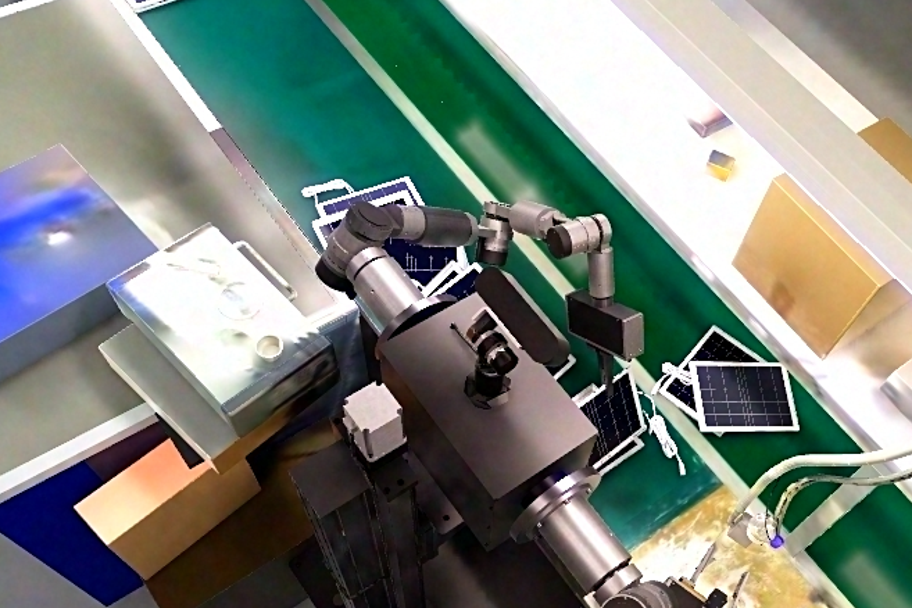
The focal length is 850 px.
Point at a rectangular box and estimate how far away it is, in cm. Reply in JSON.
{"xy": [150, 369], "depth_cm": 159.5}
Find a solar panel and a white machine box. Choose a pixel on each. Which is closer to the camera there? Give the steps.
Solar panel: pixel (735, 399), depth ≈ 179.2 cm
White machine box: pixel (174, 313), depth ≈ 155.2 cm
Comparison: 155.2 < 179.2
Answer: white machine box
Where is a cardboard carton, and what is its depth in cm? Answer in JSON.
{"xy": [176, 497], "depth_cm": 167.2}
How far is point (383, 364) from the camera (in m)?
1.233
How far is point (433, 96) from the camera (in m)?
2.105
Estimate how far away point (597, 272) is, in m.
1.431
